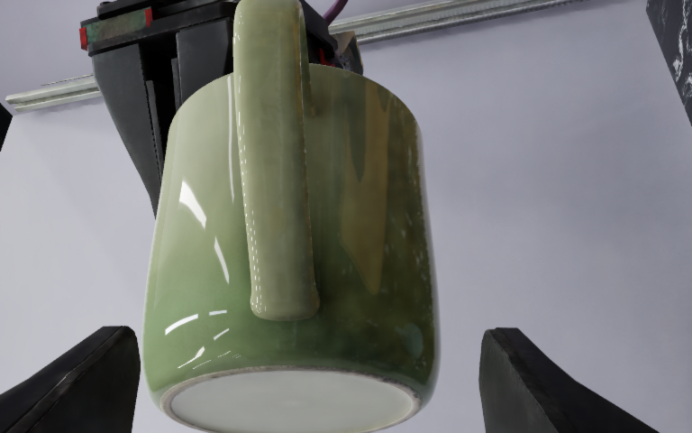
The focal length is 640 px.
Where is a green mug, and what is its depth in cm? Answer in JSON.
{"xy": [323, 182], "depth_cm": 16.5}
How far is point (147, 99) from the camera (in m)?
0.221
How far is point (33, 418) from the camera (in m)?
0.083
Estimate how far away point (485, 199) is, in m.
0.747
